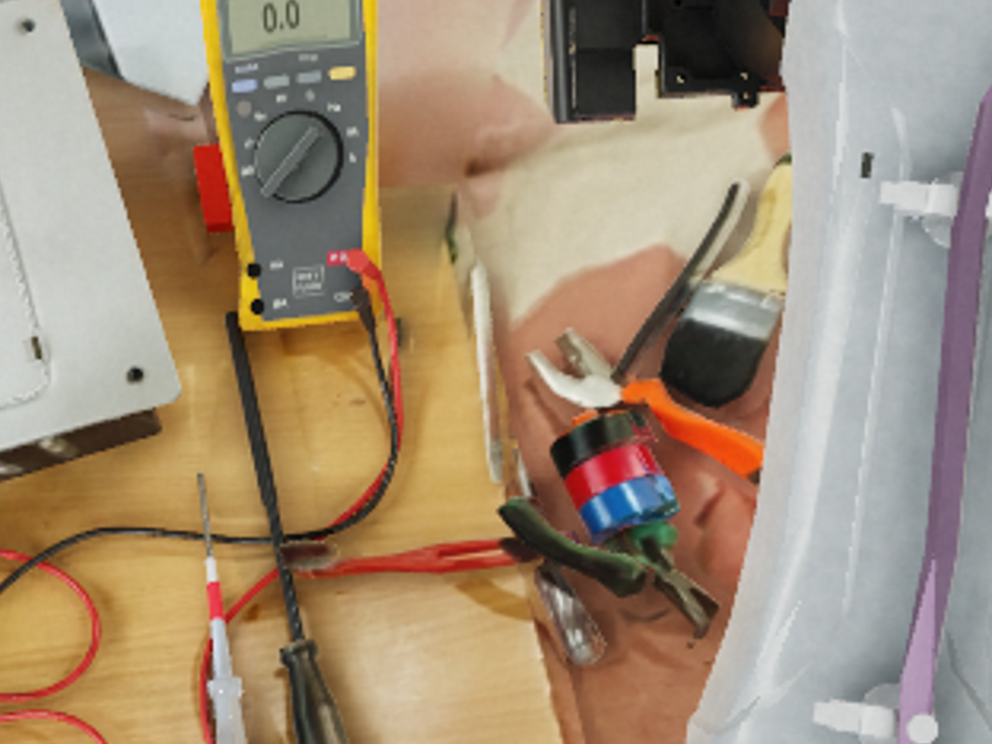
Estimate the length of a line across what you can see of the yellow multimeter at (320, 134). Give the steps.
Physical size ≈ 8.1 cm
Endpoints: (221, 146), (377, 128)
Size in pixels = √((377 − 221)² + (146 − 128)²) = 157 px
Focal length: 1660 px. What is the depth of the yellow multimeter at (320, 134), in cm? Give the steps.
Distance = focal length × physical size / size in pixels = 1660 × 8.1 / 157 = 85.6 cm
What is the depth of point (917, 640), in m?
0.311
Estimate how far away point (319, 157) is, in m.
0.856
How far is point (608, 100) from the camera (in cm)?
53.3
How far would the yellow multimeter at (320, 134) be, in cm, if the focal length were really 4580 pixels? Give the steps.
Distance = focal length × physical size / size in pixels = 4580 × 8.1 / 157 = 236.3 cm
